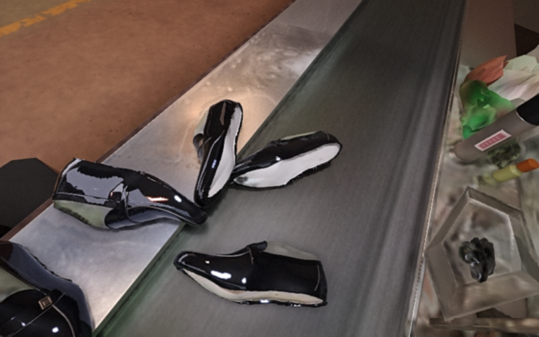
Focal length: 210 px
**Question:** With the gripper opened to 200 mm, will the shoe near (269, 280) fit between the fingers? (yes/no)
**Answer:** Yes.

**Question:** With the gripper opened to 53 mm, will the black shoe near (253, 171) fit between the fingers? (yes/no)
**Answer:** No.

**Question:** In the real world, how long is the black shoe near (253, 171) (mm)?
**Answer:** 247

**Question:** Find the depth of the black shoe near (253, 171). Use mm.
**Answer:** 449

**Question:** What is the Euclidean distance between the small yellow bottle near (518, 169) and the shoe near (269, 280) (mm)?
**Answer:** 706

